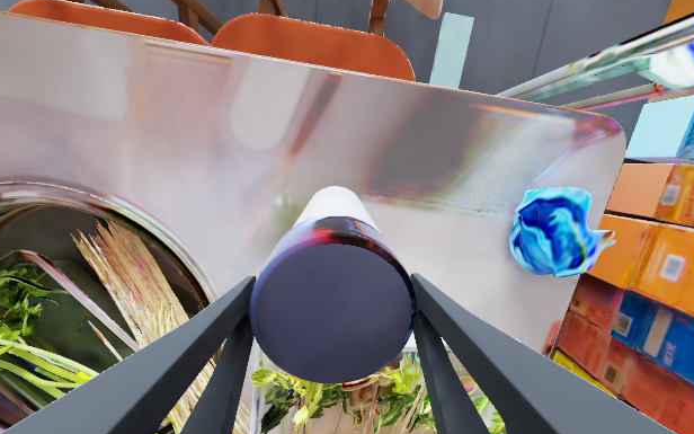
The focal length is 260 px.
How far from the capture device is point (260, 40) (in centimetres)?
51.2

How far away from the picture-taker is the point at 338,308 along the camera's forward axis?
0.312ft

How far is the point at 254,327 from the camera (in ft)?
0.313

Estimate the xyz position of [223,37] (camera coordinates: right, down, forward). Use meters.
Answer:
(-0.244, -0.351, 0.508)

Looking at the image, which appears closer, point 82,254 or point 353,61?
point 82,254

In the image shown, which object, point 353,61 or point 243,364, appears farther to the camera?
point 353,61

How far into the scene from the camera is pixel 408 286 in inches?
3.76

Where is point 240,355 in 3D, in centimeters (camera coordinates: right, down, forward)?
(-3.7, 4.9, 8.8)

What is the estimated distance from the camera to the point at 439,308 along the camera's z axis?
0.079 metres

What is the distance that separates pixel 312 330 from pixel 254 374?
192 mm

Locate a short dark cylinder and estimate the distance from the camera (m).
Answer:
(361,300), 0.095 m

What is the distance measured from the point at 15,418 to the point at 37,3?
0.708 m

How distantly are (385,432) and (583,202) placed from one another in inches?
13.90

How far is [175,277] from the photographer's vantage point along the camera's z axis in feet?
1.163

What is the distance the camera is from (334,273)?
9.2 cm

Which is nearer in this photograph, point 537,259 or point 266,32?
point 537,259

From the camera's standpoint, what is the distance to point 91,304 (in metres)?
0.303

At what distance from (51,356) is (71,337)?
61 mm
